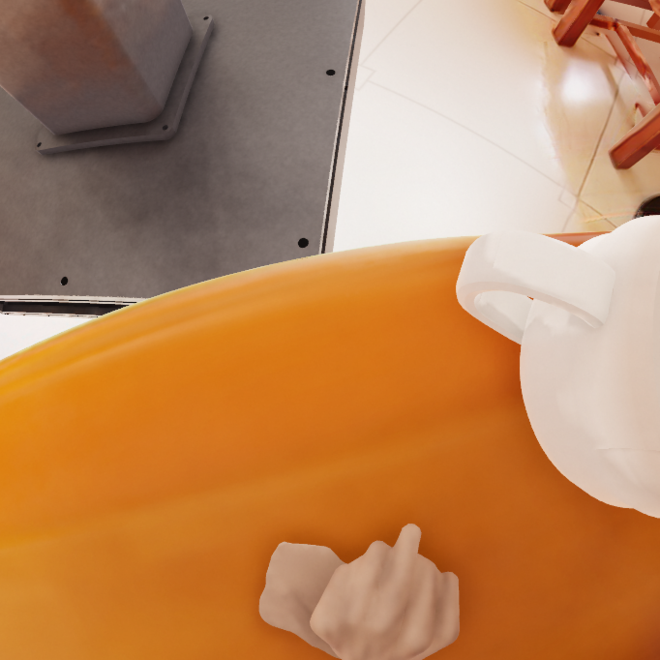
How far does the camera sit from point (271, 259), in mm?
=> about 378 mm
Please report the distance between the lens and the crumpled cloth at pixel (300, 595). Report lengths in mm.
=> about 130 mm
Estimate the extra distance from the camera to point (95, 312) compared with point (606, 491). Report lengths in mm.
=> about 423 mm
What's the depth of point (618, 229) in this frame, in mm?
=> about 95 mm
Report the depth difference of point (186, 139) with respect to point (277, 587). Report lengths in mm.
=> about 271 mm
